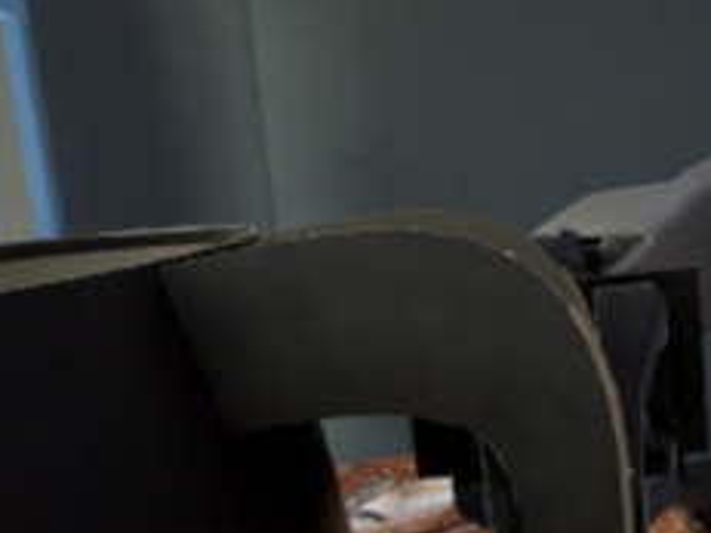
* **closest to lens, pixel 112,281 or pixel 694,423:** pixel 112,281
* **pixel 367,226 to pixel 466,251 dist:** 4.1cm
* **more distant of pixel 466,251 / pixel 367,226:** pixel 367,226
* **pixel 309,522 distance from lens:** 13.2cm
